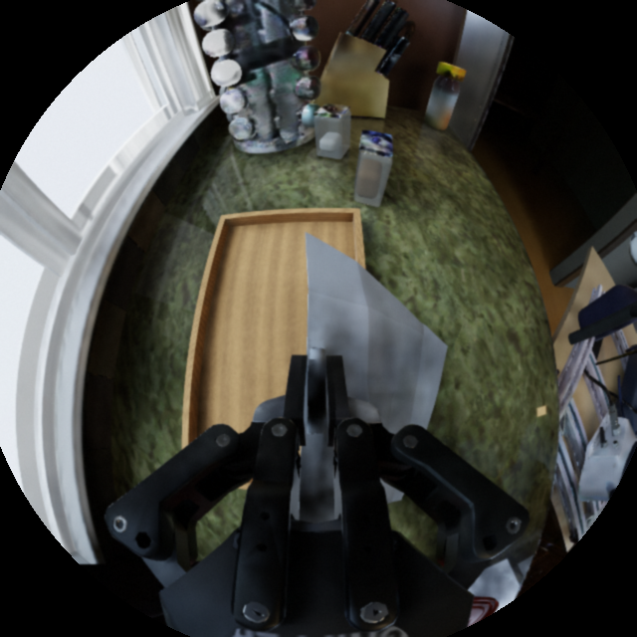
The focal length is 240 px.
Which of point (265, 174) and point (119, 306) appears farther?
point (265, 174)

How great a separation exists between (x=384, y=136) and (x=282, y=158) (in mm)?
201

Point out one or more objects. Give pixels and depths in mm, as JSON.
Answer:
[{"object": "bottle", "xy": [437, 105], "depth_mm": 334}, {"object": "wooden tray wall", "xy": [192, 353], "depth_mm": 215}, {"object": "shaker", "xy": [377, 174], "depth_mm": 243}, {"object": "knives", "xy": [383, 67], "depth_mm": 285}]

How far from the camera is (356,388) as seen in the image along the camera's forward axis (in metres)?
0.135

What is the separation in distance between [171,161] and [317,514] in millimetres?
528

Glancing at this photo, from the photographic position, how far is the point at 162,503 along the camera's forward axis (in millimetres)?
43

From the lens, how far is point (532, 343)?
8.80 inches

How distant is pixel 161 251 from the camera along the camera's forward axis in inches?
11.57

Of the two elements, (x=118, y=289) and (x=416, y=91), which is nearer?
(x=118, y=289)

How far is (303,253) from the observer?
0.267 m

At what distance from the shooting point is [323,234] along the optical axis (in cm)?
27.5

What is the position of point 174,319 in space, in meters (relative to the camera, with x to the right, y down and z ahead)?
(-0.178, 0.002, 0.255)

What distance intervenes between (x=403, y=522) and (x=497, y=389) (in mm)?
180

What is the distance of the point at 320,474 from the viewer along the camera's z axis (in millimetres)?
107

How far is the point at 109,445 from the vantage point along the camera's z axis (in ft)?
0.648

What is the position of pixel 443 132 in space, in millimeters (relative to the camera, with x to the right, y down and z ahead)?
(303, -451, 392)

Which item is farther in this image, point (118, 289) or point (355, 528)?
point (118, 289)

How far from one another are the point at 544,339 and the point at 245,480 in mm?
380
